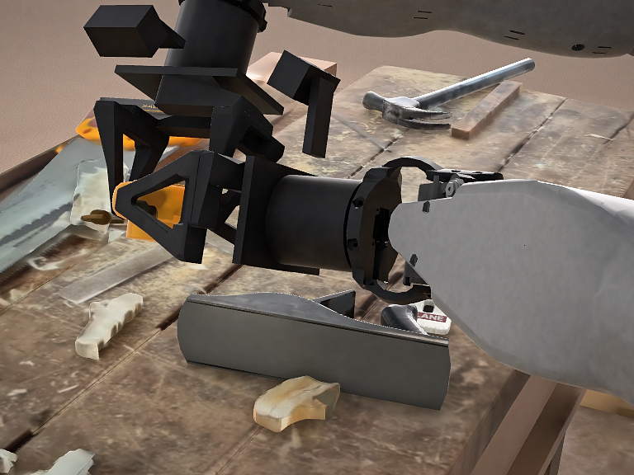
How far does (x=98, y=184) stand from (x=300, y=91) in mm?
542

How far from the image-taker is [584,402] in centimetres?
235.0

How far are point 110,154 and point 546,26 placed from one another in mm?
339

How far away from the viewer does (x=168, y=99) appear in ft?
2.438

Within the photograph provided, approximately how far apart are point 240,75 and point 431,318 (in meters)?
0.331

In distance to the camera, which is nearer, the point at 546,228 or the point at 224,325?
the point at 546,228

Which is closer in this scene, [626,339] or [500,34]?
[626,339]

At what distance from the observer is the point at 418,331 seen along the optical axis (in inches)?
34.36

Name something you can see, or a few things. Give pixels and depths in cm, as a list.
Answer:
- brown wooden strip (478, 112): 140.8 cm

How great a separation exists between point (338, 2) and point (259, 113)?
4.89 inches

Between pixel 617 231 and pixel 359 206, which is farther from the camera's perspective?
pixel 359 206

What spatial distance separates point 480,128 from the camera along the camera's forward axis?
138.3 cm

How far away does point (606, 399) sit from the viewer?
2327 millimetres

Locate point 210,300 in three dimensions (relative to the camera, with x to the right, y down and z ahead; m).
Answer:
(-0.083, 0.049, 0.862)

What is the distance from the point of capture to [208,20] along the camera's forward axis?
0.756 metres

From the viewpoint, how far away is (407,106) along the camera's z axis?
1.374m

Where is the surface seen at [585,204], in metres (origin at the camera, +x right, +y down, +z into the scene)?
(0.122, -0.015, 0.503)

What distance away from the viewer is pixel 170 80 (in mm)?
747
